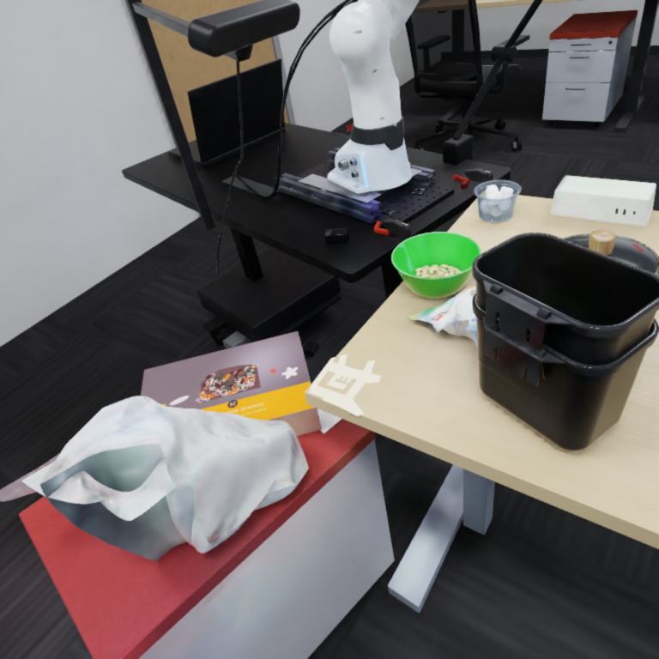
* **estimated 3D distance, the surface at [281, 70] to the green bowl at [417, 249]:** 1.07 meters.
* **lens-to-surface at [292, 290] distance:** 2.09 meters.
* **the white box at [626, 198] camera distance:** 1.00 meters.
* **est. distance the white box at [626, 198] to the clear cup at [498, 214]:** 0.24 meters.
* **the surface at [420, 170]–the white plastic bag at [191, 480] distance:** 0.97 meters.
